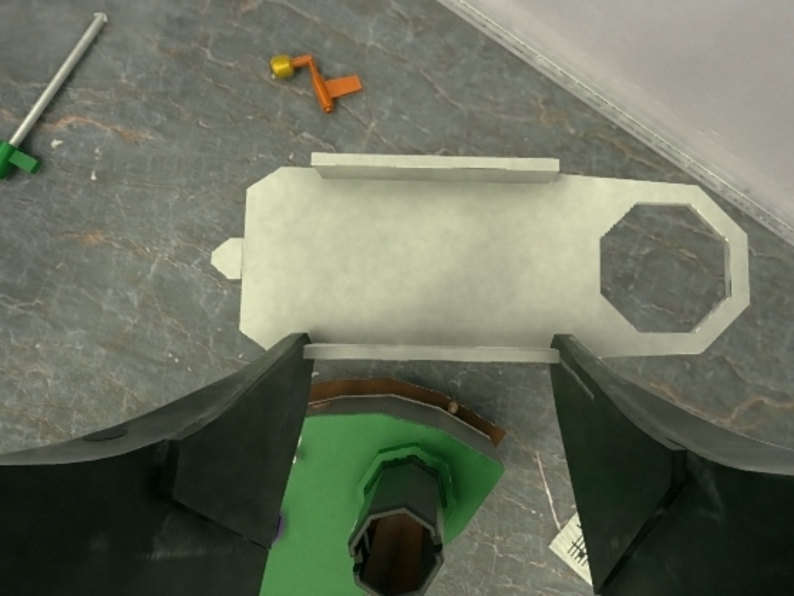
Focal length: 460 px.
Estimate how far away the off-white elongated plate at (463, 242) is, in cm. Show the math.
True span: about 18.2 cm
Edge pixels: (212, 254), (748, 263)
Apparent span = sqrt((748 - 212)^2 + (263 - 254)^2) = 536 px
Distance = focal length * true span / apparent span = 460 * 18.2 / 536 = 15.6 cm
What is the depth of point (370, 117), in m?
0.43
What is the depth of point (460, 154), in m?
0.43
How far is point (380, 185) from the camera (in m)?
0.16
